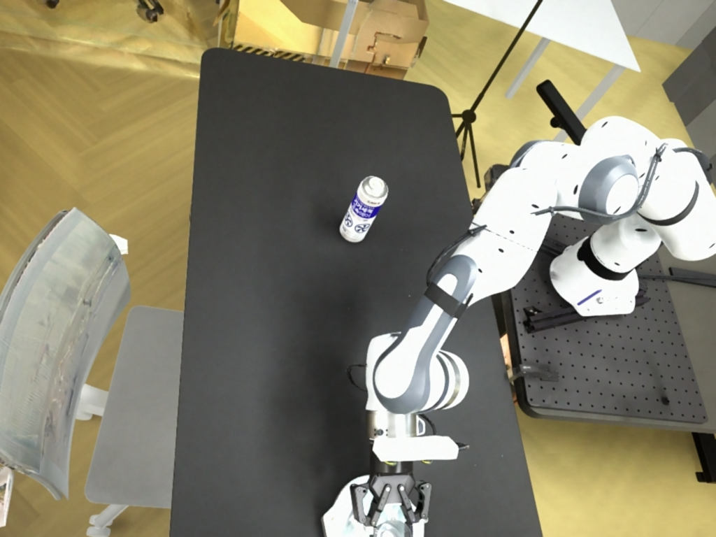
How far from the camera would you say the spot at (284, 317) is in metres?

1.22

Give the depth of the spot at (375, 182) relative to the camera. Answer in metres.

1.23

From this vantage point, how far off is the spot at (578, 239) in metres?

1.55

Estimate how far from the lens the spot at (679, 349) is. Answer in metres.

1.46

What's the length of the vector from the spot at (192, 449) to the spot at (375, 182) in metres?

0.62

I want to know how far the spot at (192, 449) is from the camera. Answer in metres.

1.04

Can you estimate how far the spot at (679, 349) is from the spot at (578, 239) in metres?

0.36

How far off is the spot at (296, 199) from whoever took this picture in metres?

1.38

